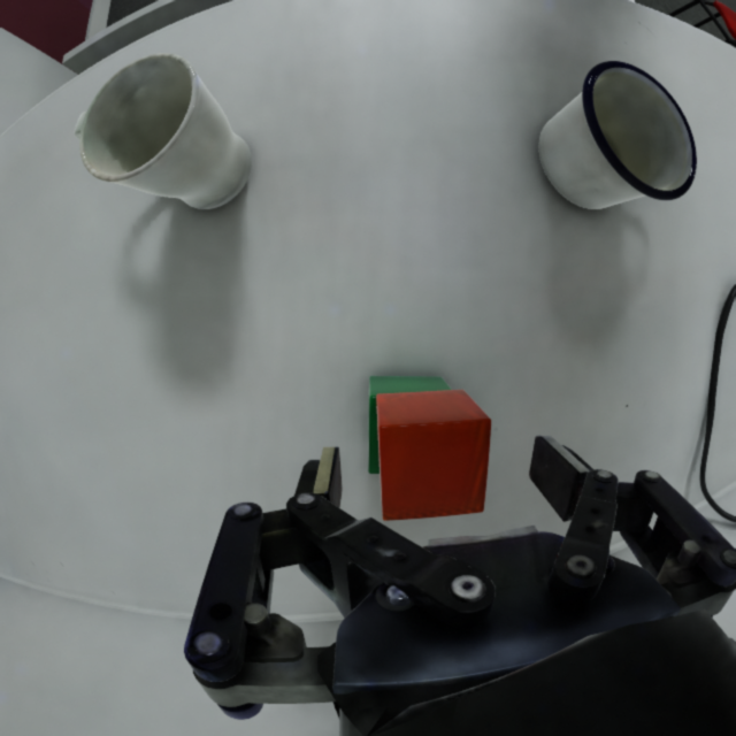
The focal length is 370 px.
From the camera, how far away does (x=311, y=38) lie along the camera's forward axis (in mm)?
196

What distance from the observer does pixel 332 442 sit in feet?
0.856

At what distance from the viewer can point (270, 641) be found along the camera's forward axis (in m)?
0.060

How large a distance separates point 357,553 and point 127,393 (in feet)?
0.867

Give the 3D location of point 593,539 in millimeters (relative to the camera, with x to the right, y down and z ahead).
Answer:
(54, 41, 70)

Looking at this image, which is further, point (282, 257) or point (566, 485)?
point (282, 257)

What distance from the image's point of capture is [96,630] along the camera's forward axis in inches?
10.45

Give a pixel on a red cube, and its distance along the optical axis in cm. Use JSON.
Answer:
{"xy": [421, 430], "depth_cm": 15.2}

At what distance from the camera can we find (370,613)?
0.203 feet

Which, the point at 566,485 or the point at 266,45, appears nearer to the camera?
the point at 566,485

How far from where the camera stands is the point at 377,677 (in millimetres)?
47

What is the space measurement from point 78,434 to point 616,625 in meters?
0.384

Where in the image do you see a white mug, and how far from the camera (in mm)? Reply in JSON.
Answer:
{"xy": [162, 136], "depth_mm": 178}

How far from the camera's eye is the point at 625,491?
101 mm

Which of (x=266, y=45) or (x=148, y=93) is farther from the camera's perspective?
(x=266, y=45)

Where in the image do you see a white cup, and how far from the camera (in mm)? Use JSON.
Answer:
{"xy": [615, 147], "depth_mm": 206}

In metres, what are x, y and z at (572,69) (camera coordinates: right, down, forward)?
(0.168, -0.246, 0.197)

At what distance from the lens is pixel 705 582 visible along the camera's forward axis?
0.055 metres

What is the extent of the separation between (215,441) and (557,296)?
0.277m

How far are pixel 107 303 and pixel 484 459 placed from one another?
11.36 inches
